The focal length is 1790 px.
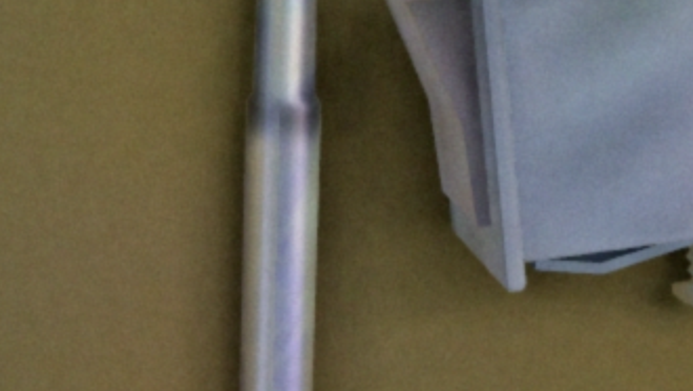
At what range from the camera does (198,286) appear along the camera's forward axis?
0.179 meters

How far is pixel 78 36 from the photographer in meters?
0.173

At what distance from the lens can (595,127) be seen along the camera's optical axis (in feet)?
0.505

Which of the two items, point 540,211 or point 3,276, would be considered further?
point 3,276

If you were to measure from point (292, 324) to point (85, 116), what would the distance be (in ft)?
0.095

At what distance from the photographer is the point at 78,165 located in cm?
17.5

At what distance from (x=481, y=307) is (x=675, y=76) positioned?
0.037 m

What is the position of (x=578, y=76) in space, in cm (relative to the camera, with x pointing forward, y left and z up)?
(15.3, -1.9, 1.0)

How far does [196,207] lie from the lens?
17.7cm

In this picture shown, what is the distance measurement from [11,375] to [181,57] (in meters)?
0.037

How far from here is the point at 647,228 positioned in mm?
156

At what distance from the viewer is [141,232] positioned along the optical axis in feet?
0.581

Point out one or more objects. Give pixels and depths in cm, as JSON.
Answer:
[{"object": "long silver metal rod", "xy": [284, 192], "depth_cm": 16.9}, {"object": "grey switch block", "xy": [544, 85], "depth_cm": 15.3}]

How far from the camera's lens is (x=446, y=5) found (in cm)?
15.3

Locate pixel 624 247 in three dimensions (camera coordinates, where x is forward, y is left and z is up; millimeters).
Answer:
(157, -24, -4)
